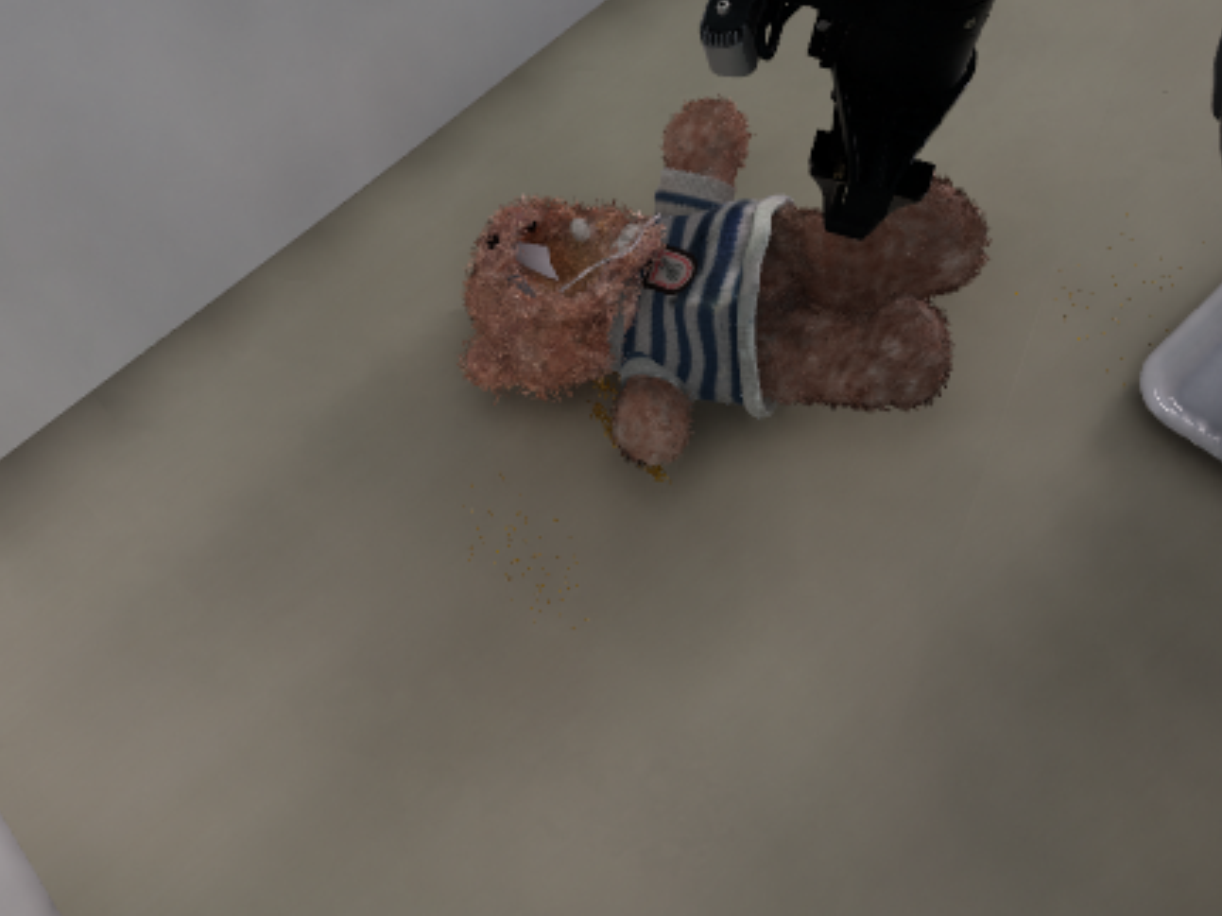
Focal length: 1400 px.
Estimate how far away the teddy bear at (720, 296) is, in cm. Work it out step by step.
Physical size ≈ 25.6 cm
Edges: (493, 214), (946, 378)
Size in the image = √((946 - 493)² + (378 - 214)²) = 482 px
Distance from the camera = focal length × physical size / size in the image = 1400 × 25.6 / 482 = 74.4 cm
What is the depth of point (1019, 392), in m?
0.783
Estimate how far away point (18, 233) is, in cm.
81.1
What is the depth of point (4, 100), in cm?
75.2
